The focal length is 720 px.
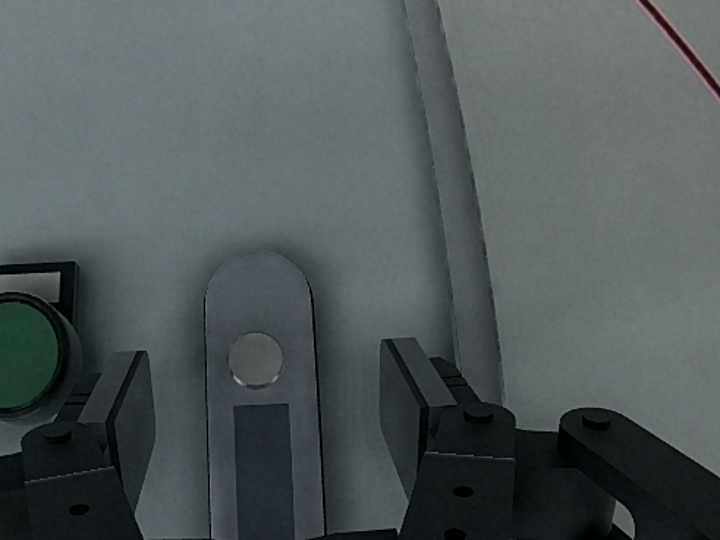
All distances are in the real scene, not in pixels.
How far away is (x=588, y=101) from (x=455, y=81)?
4.0cm

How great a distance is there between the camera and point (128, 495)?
0.390 feet

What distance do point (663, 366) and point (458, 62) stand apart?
99 mm

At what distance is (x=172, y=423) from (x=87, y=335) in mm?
31

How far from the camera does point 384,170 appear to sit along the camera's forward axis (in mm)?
192

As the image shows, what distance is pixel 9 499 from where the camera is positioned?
0.10m

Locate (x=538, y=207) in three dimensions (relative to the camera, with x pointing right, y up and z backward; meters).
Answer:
(0.047, 0.016, -0.185)

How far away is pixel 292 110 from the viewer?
0.639ft

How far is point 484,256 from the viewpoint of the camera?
7.12 inches

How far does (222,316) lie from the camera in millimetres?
165

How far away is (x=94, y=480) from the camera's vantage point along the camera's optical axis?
83 mm

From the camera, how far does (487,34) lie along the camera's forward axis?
7.95 inches

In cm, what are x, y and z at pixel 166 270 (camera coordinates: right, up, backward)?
(-4.8, 0.0, -17.7)

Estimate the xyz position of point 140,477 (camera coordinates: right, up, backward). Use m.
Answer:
(-0.041, -0.040, -0.131)

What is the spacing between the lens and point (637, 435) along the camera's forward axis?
0.10m
